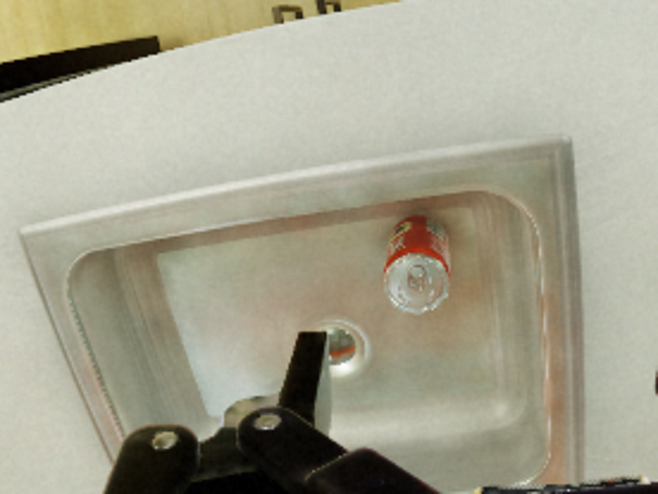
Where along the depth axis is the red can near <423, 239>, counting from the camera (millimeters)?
540 mm
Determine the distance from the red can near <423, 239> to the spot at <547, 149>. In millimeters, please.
134 mm
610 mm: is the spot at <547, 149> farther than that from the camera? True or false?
false
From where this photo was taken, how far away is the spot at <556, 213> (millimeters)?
475 mm
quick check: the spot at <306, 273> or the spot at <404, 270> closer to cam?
the spot at <404, 270>
